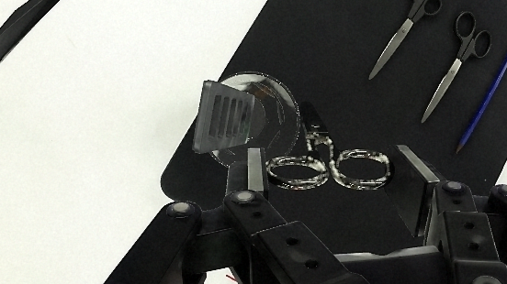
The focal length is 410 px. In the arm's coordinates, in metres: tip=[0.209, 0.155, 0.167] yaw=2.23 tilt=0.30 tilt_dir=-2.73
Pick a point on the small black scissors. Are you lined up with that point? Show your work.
Small black scissors: at (415, 15)
Where the gripper would land: (259, 128)
Offset right in the image ≈ 0.185 m
Offset up in the image ≈ 0.128 m
Image right, in the arm's axes = (cos(yaw), sin(yaw)) = (cos(2.23), sin(2.23)) = (-0.612, 0.790)
Image up, in the arm's axes = (-sin(yaw), cos(yaw)) = (-0.790, -0.612)
Move = offset right * image right + offset up * image up = 0.185 * (-0.612, 0.790) + 0.128 * (-0.790, -0.612) = (-0.214, 0.068) m
Target = tip + move = (0.209, 0.155) + (-0.214, 0.068) = (-0.005, 0.223) m
Distance to move = sqrt((-0.214)^2 + 0.068^2) = 0.225 m
Lined up (within 0.02 m)? 0.225 >= 0.02, so no
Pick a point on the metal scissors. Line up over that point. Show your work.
Metal scissors: at (309, 113)
Where the gripper would land: (259, 128)
Offset right in the image ≈ 0.011 m
Offset up in the image ≈ 0.021 m
Image right, in the arm's axes = (cos(yaw), sin(yaw)) = (cos(2.23), sin(2.23)) = (-0.612, 0.790)
Image up, in the arm's axes = (-sin(yaw), cos(yaw)) = (-0.790, -0.612)
Move = offset right * image right + offset up * image up = 0.011 * (-0.612, 0.790) + 0.021 * (-0.790, -0.612) = (-0.023, -0.004) m
Target = tip + move = (0.209, 0.155) + (-0.023, -0.004) = (0.186, 0.151) m
Distance to move = sqrt((-0.023)^2 + (-0.004)^2) = 0.023 m
Lined up before moving (within 0.02 m)? 0.023 >= 0.02, so no
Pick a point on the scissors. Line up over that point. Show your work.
Scissors: at (468, 50)
Where the gripper would land: (259, 128)
Offset right in the image ≈ 0.258 m
Offset up in the image ≈ 0.088 m
Image right, in the arm's axes = (cos(yaw), sin(yaw)) = (cos(2.23), sin(2.23)) = (-0.612, 0.790)
Image up, in the arm's axes = (-sin(yaw), cos(yaw)) = (-0.790, -0.612)
Move = offset right * image right + offset up * image up = 0.258 * (-0.612, 0.790) + 0.088 * (-0.790, -0.612) = (-0.227, 0.150) m
Target = tip + move = (0.209, 0.155) + (-0.227, 0.150) = (-0.018, 0.305) m
Distance to move = sqrt((-0.227)^2 + 0.150^2) = 0.272 m
Lined up before moving (within 0.02 m)? 0.272 >= 0.02, so no
